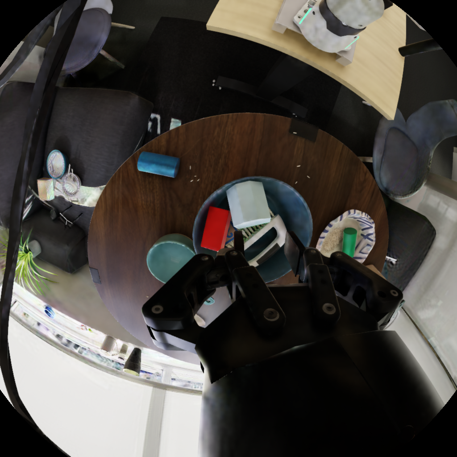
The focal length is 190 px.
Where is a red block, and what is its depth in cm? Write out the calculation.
Pixel: (217, 228)
Edge pixels: (211, 249), (221, 208)
Span in pixels = sqrt((221 - 211)**2 + (249 - 208)**2) = 42 px
True span ~ 5.8 cm
Depth = focal length * true span / span in pixels = 190 * 5.8 / 42 = 26.2 cm
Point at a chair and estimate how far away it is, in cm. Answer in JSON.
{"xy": [413, 155], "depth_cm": 82.8}
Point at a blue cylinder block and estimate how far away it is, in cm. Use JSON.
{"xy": [159, 167], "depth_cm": 25.6}
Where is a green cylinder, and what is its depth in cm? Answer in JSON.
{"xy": [351, 241], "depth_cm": 32.2}
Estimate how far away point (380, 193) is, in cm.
31.2
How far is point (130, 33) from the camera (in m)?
0.787
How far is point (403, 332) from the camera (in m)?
0.889
